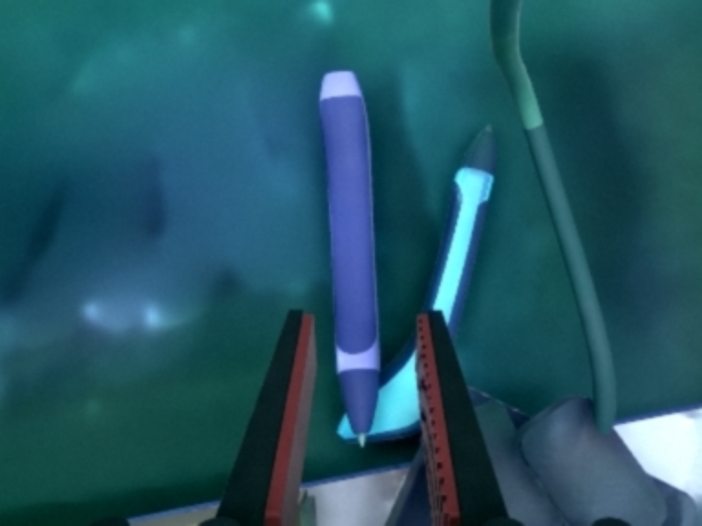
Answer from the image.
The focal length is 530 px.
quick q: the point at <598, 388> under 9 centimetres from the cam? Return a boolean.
False
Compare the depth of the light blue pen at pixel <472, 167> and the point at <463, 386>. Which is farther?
The light blue pen at pixel <472, 167>
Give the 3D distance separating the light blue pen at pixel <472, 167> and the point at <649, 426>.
About 15.0 centimetres
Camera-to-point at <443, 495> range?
About 10.8 centimetres
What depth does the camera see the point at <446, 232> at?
About 26.4 centimetres
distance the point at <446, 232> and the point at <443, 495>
About 17.1 centimetres
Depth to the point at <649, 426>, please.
About 24.6 centimetres
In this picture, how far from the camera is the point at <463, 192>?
About 26.6 centimetres
